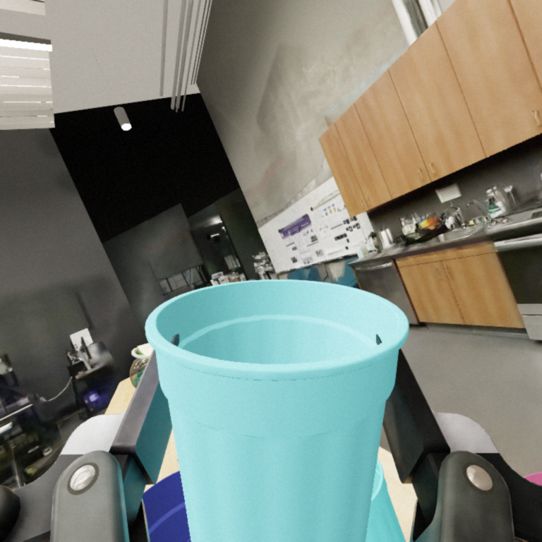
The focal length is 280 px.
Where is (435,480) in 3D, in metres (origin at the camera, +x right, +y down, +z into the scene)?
(0.037, 0.047, 0.064)

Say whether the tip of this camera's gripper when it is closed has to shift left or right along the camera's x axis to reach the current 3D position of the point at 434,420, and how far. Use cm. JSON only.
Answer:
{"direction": "right", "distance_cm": 3.9}

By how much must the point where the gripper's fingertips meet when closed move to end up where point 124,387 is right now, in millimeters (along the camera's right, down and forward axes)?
(-816, 623, 1471)

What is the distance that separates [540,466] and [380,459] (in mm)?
1480

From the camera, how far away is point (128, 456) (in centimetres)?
6.7

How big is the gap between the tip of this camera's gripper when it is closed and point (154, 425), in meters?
0.049

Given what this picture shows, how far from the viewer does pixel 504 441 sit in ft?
4.771

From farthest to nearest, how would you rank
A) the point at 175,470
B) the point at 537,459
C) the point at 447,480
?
1. the point at 537,459
2. the point at 175,470
3. the point at 447,480

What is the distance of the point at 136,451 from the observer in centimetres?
6.7

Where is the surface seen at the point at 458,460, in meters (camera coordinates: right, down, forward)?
(0.041, 0.041, 0.062)

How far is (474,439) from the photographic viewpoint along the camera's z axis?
7.0 centimetres

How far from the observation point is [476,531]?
5.2 cm

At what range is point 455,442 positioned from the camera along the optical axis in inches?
2.73

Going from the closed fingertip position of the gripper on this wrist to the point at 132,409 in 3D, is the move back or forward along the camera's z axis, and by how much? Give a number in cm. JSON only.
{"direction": "back", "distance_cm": 3.5}

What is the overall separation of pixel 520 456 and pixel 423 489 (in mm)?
1909

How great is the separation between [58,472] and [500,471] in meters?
0.100

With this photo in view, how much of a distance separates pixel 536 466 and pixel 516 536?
1871mm

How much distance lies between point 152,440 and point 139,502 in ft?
0.046

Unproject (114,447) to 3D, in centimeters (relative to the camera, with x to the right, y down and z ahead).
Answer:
(-3.7, 4.1, 6.7)

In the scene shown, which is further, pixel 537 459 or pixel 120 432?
pixel 537 459

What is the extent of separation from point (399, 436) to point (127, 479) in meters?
0.070

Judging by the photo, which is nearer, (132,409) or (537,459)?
(132,409)

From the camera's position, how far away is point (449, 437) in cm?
7.1

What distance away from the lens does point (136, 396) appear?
0.077 m

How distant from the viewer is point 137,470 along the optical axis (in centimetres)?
7.1

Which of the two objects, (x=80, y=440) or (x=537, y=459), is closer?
(x=80, y=440)

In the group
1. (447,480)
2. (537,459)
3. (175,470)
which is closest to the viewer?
(447,480)
